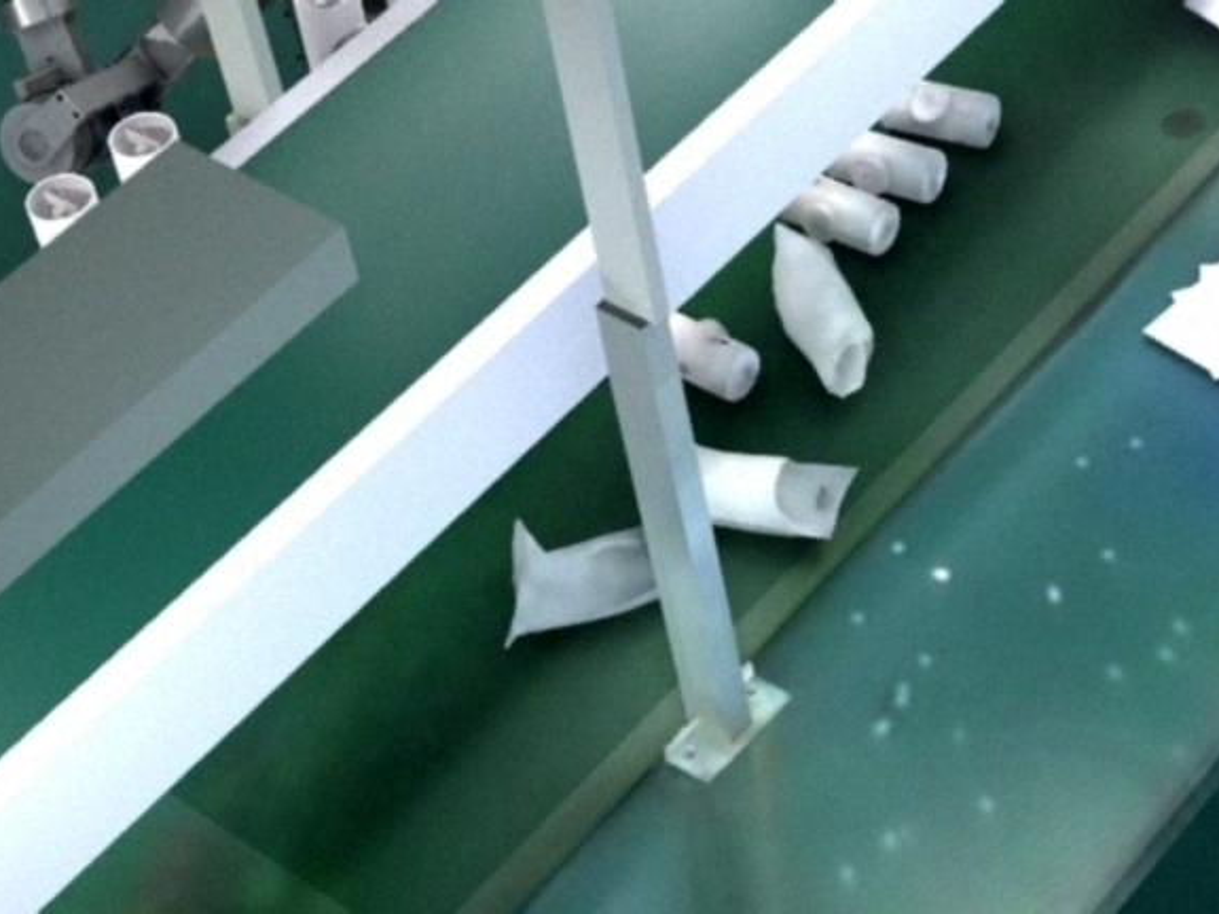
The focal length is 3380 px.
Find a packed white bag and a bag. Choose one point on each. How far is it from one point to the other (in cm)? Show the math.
Packed white bag: pixel (798, 284), depth ~ 265.5 cm
Bag: pixel (807, 508), depth ~ 253.3 cm
Gap in the image plane ~ 17.5 cm
Depth gap = 265.5 - 253.3 = 12.2 cm
Distance = sqrt(gap in the image plane**2 + depth gap**2) = sqrt(17.5**2 + 12.2**2) = 21.3 cm
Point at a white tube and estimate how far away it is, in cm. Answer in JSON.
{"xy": [978, 113], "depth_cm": 280.0}
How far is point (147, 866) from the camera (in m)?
2.42
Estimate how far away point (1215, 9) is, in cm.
288.8
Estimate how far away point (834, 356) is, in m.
2.61
